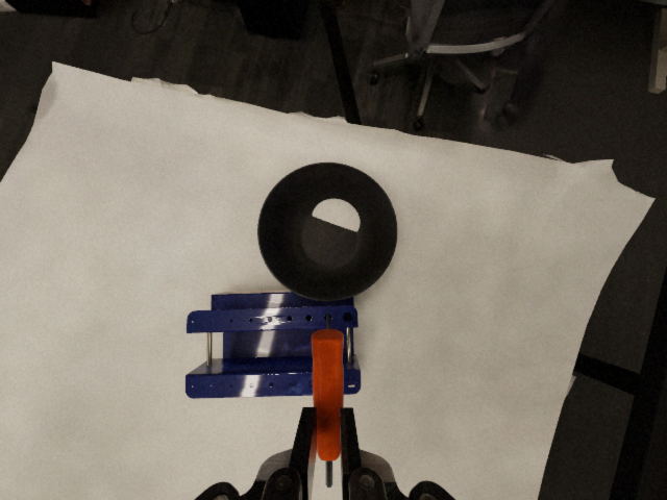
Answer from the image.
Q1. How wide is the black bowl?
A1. 17.4 centimeters.

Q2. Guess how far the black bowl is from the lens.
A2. 32.1 centimeters.

